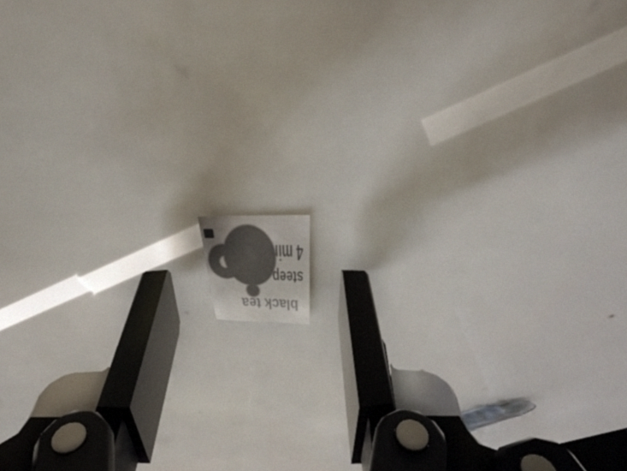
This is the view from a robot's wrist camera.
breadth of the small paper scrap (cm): 2.7
